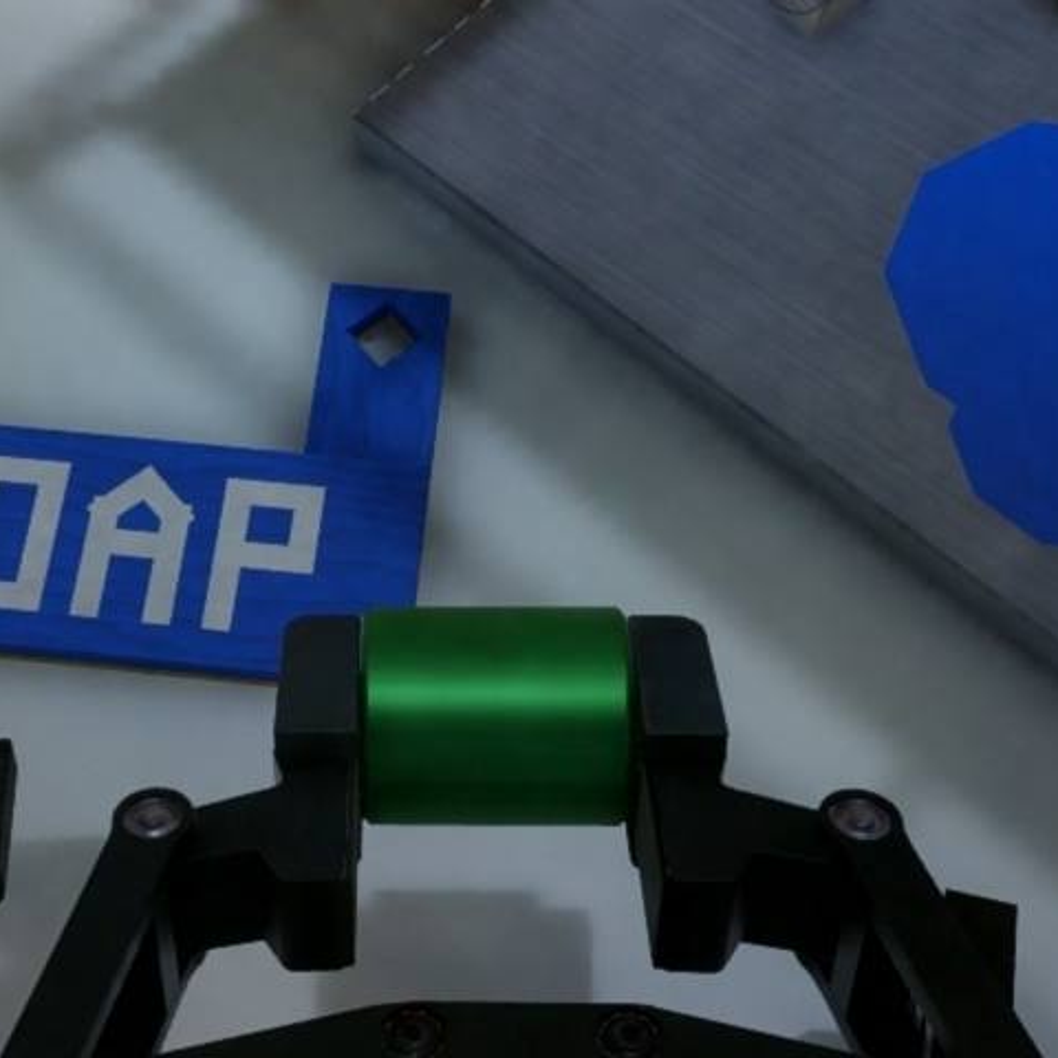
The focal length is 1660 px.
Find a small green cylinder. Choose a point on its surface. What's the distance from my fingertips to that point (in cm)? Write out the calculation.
Where the fingertips would meet: pixel (492, 700), depth ≈ 17.3 cm
Small green cylinder: pixel (448, 706), depth ≈ 16.1 cm
Ahead = object depth - fingertip depth = 16.1 - 17.3 = -1.2 cm
Right of the fingertips ≈ -0.5 cm
Down from the fingertips ≈ -0.1 cm
Straight-line distance = √(ahead² + right² + down²) = √((-1.2)² + (-0.5)² + (-0.1)²) = 1.3 cm
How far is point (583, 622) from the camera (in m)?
0.17
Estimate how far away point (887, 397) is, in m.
0.31
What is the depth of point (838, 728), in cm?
29.3
